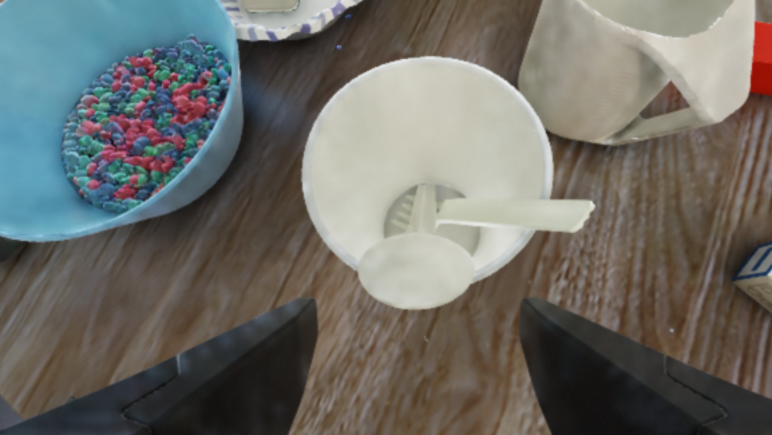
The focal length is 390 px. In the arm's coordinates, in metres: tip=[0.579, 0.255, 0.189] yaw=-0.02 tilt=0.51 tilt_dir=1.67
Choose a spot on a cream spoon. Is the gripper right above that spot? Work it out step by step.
Cream spoon: pixel (422, 267)
Spot straight below the gripper: (431, 318)
Gap right in the picture ≈ 0.001 m
Gap up in the picture ≈ 0.015 m
Picture right, in the arm's axes = (cos(yaw), sin(yaw)) = (cos(-0.02), sin(-0.02)) = (1.000, -0.020)
Picture up, in the arm's axes = (-sin(yaw), cos(yaw)) = (0.020, 1.000)
Move = gap right × picture right + gap up × picture up = 0.001 × (1.000, -0.020) + 0.015 × (0.020, 1.000) = (0.001, 0.015) m
New position = tip + move = (0.579, 0.255) + (0.001, 0.015) = (0.580, 0.270) m
Length of the move = √(0.001² + 0.015²) = 0.015 m
Lined up (within 0.02 m)? 0.015 < 0.02, so yes
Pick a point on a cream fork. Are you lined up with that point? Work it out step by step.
Cream fork: pixel (497, 216)
Spot straight below the gripper: (431, 318)
Gap right in the picture ≈ 0.026 m
Gap up in the picture ≈ 0.036 m
Picture right, in the arm's axes = (cos(yaw), sin(yaw)) = (cos(-0.02), sin(-0.02)) = (1.000, -0.020)
Picture up, in the arm's axes = (-sin(yaw), cos(yaw)) = (0.020, 1.000)
Move = gap right × picture right + gap up × picture up = 0.026 × (1.000, -0.020) + 0.036 × (0.020, 1.000) = (0.027, 0.035) m
New position = tip + move = (0.579, 0.255) + (0.027, 0.035) = (0.606, 0.290) m
Length of the move = √(0.027² + 0.035²) = 0.044 m
Lined up (within 0.02 m)? 0.044 ≥ 0.02, so no
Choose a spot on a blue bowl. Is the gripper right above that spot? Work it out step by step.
Blue bowl: pixel (162, 106)
Spot straight below the gripper: (431, 318)
Gap right in the picture ≈ -0.174 m
Gap up in the picture ≈ 0.135 m
Picture right, in the arm's axes = (cos(yaw), sin(yaw)) = (cos(-0.02), sin(-0.02)) = (1.000, -0.020)
Picture up, in the arm's axes = (-sin(yaw), cos(yaw)) = (0.020, 1.000)
Move = gap right × picture right + gap up × picture up = -0.174 × (1.000, -0.020) + 0.135 × (0.020, 1.000) = (-0.171, 0.138) m
New position = tip + move = (0.579, 0.255) + (-0.171, 0.138) = (0.408, 0.393) m
Length of the move = √((-0.171)² + 0.138²) = 0.220 m
Lined up (within 0.02 m)? 0.220 ≥ 0.02, so no
